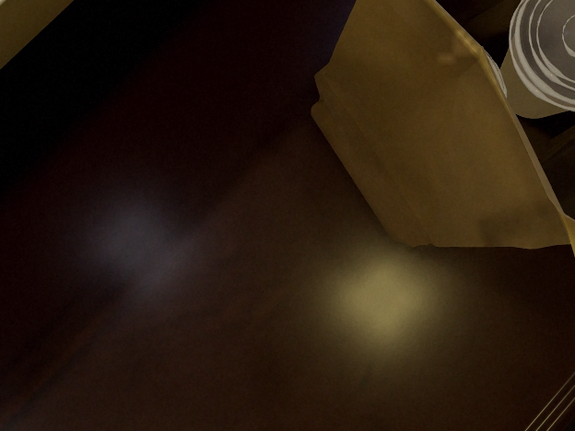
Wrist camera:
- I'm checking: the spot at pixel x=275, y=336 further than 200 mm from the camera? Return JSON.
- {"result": true}
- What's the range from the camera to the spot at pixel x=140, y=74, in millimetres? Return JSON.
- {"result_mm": 450}
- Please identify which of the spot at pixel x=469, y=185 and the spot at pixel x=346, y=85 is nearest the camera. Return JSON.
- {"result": "spot at pixel x=469, y=185"}
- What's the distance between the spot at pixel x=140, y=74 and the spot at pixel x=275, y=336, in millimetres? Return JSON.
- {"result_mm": 219}
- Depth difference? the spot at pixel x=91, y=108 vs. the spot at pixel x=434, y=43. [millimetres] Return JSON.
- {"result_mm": 230}
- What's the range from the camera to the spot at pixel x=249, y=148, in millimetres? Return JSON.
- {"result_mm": 443}
